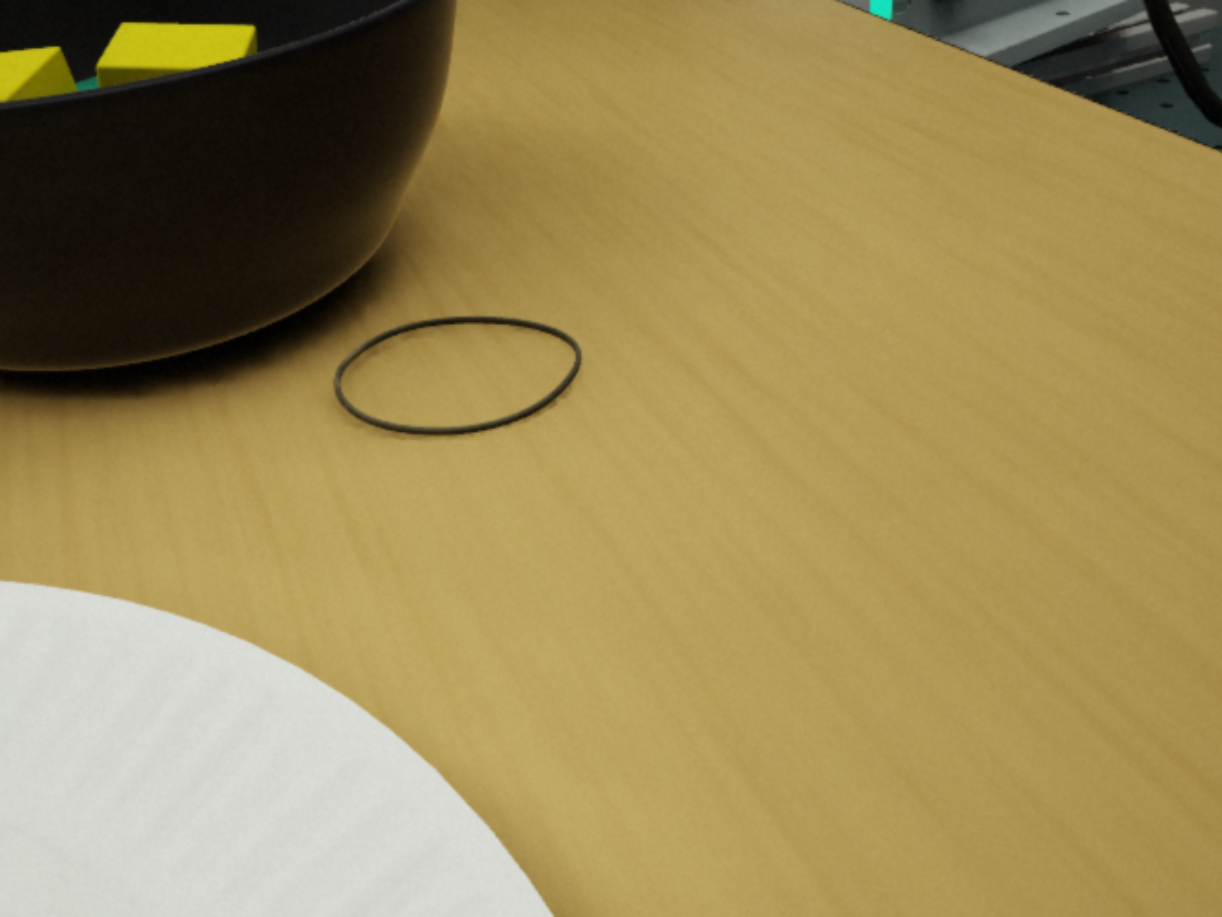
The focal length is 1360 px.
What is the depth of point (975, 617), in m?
0.196
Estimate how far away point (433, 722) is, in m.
0.189
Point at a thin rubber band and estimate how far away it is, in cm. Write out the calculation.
Pixel: (431, 429)
Opposite edges: (335, 376), (575, 376)
Size in the image = 575 - 335 = 240 px
Real size ~ 4.8 cm
Depth = focal length * real size / size in the image = 1360 * 4.8 / 240 = 27.2 cm
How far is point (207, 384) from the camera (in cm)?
28.1
